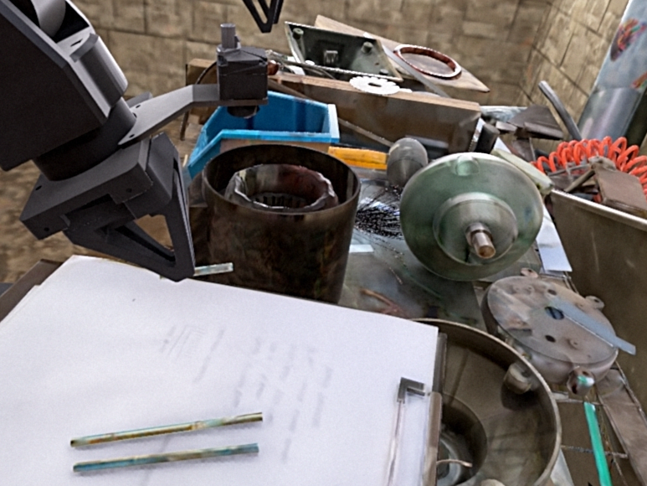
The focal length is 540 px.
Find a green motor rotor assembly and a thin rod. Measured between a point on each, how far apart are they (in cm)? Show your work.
Green motor rotor assembly: pixel (468, 222), depth ≈ 54.8 cm
Thin rod: pixel (159, 460), depth ≈ 30.4 cm
Offset in the image plane ≈ 28.8 cm
Depth offset = 54.8 − 30.4 = 24.4 cm
Total distance = √(offset in the image plane² + depth offset²) = √(28.8² + 24.4²) = 37.7 cm
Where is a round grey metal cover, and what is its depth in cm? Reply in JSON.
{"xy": [581, 364], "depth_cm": 55.9}
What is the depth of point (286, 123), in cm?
80.0
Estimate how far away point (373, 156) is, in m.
0.817
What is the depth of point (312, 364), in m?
0.364
